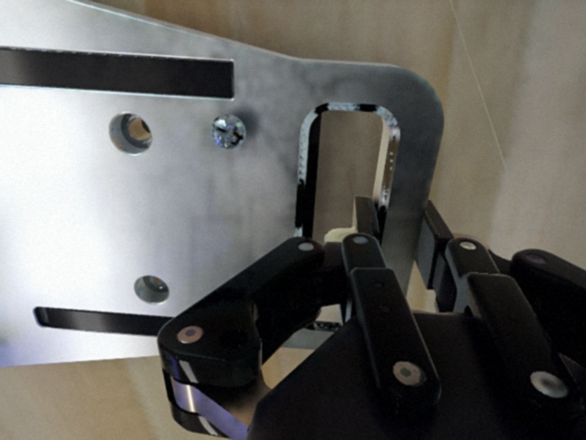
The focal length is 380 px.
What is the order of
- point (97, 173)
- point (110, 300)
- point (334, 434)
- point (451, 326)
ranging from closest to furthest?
point (334, 434), point (451, 326), point (97, 173), point (110, 300)

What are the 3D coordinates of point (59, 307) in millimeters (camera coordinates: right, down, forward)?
(-108, 41, 175)

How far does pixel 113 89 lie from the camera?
130mm

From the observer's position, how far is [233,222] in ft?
0.49

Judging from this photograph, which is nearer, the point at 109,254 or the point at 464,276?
the point at 464,276

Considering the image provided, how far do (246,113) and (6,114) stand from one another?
8.8cm

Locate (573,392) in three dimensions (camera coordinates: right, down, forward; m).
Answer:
(0.050, 0.031, 0.067)

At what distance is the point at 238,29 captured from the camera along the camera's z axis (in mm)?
164

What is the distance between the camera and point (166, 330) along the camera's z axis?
3.35 inches

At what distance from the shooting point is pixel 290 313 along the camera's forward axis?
4.91 inches

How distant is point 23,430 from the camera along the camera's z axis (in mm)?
271

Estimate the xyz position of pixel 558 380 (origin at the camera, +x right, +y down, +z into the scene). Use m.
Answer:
(0.049, 0.030, 0.069)

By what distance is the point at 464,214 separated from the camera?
0.714 ft

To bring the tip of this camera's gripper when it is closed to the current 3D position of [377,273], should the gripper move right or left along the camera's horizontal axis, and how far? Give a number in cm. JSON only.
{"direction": "left", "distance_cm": 2.1}

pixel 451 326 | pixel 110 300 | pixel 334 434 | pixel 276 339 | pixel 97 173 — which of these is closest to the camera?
pixel 334 434

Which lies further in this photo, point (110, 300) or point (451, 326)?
point (110, 300)

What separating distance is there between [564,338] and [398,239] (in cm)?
6.1

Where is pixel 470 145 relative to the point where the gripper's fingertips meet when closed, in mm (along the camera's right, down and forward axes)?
(50, -38, 31)

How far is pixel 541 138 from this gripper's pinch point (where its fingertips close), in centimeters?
10.3

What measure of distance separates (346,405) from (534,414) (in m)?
0.03

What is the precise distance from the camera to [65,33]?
0.407ft

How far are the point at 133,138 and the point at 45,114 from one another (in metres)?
0.03

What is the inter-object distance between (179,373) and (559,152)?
0.724 feet

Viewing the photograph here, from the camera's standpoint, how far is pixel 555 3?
6.67 inches

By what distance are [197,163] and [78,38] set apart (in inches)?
2.17

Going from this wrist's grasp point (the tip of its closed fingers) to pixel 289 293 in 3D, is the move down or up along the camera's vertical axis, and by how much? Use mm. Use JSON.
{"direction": "down", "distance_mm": 25}
